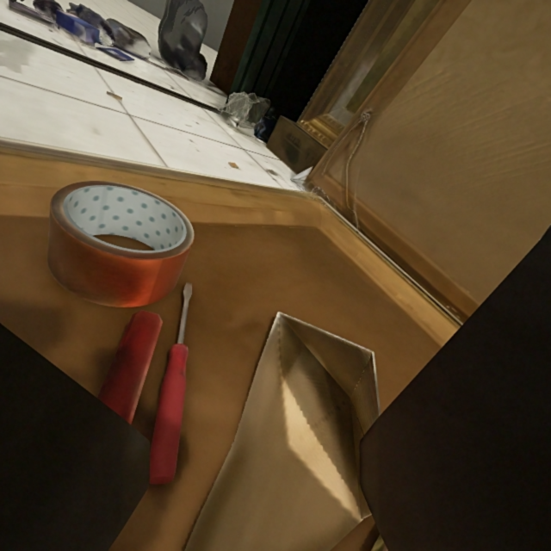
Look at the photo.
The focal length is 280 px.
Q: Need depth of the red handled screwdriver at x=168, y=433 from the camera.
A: It's roughly 15.9 cm from the lens.
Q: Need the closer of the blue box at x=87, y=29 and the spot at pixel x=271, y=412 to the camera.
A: That's the spot at pixel x=271, y=412.
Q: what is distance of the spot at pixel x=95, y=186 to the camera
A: Depth: 23.2 cm.
